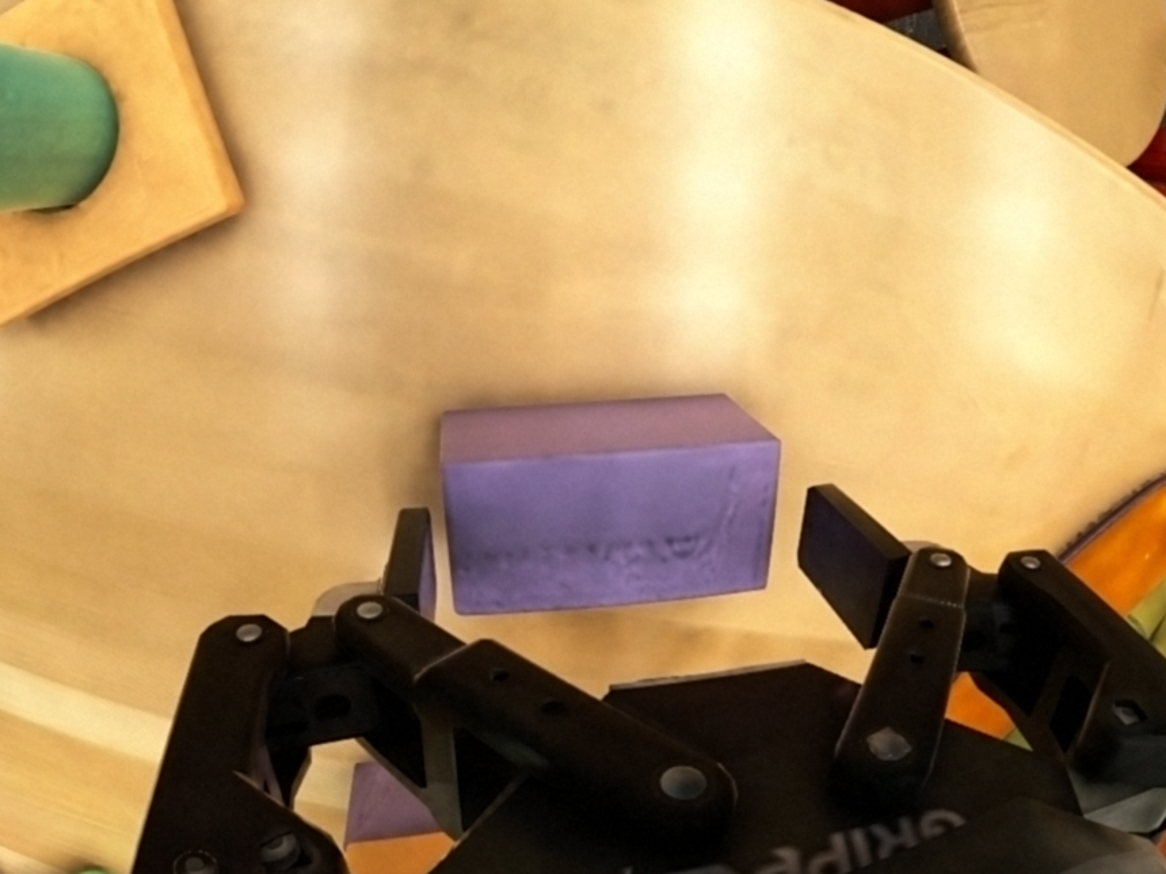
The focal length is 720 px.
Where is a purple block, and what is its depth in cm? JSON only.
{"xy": [656, 470], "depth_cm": 15.1}
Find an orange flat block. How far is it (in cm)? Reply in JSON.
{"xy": [153, 64], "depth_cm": 14.3}
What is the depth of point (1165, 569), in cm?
17.1
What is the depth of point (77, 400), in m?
0.18
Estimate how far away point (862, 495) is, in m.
0.20
